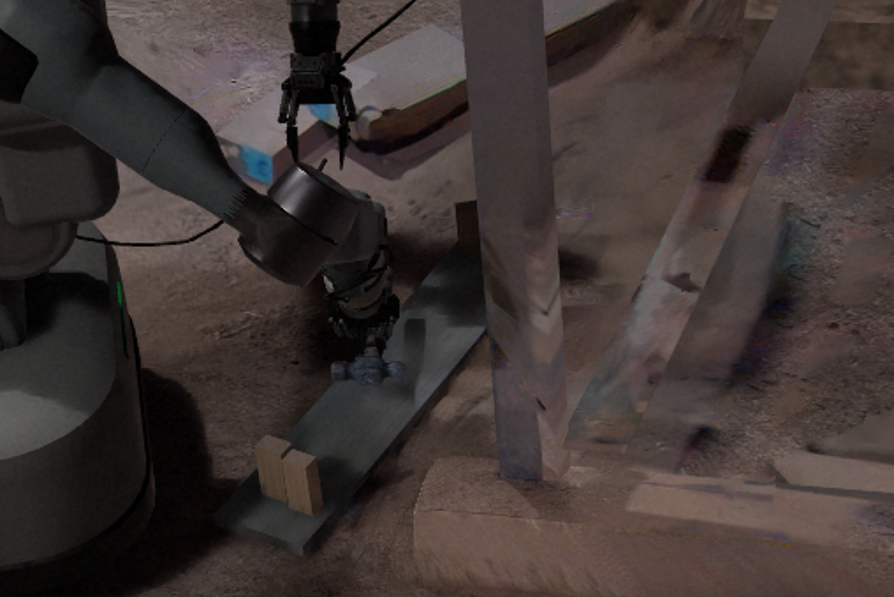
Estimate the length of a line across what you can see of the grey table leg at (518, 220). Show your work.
Physical size: about 8.7 cm
Opposite edges: (478, 223), (555, 218)
Size in pixels = sqrt((555 - 478)^2 + (223 - 218)^2) = 77 px
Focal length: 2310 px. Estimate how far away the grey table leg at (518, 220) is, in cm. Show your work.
Depth = focal length * physical size / size in pixels = 2310 * 8.7 / 77 = 261.0 cm
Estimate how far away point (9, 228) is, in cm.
266.3
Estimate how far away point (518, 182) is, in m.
2.47
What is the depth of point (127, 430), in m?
2.74
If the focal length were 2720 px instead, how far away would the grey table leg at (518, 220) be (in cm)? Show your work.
Depth = focal length * physical size / size in pixels = 2720 * 8.7 / 77 = 307.3 cm
